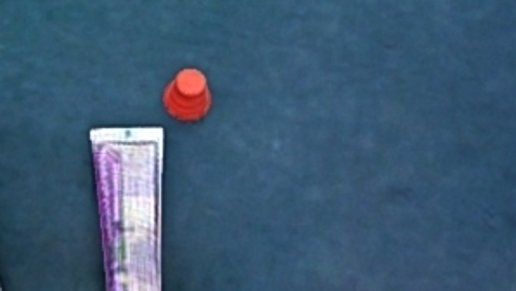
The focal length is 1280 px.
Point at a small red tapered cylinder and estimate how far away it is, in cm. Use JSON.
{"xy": [187, 97], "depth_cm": 88.9}
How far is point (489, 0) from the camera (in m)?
0.969
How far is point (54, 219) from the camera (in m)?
0.864
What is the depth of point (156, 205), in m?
0.852
